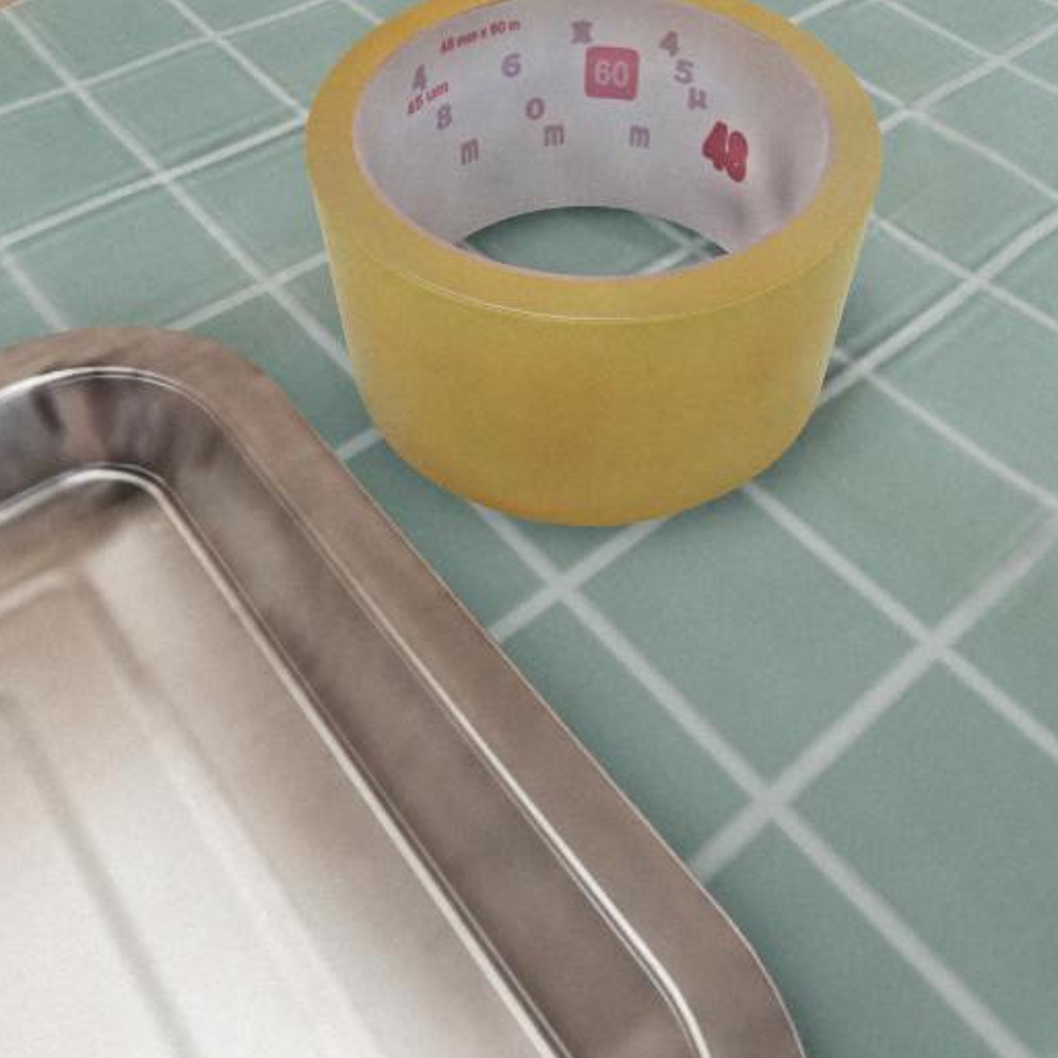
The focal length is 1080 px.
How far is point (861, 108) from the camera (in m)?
0.183
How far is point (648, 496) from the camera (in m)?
0.184
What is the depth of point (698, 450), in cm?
17.8
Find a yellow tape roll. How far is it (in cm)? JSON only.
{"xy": [634, 430], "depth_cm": 16.9}
